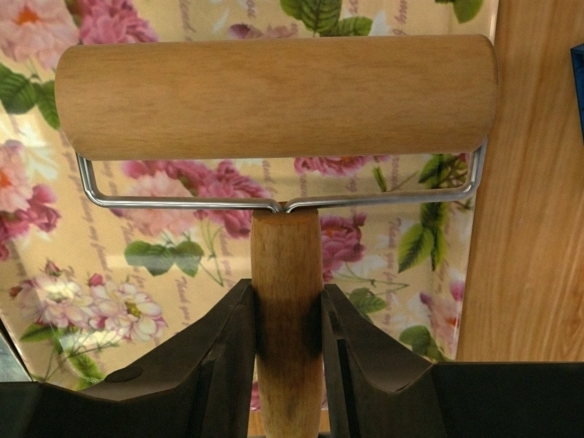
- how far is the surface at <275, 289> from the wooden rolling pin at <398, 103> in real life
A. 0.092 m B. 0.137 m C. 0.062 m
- C
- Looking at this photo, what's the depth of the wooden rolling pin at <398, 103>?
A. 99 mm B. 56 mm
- A
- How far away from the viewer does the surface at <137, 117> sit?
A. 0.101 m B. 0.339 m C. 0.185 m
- A
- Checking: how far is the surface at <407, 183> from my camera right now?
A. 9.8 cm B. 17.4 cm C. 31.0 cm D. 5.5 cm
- B
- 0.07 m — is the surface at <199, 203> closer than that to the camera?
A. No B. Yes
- A
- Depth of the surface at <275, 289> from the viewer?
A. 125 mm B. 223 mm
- A
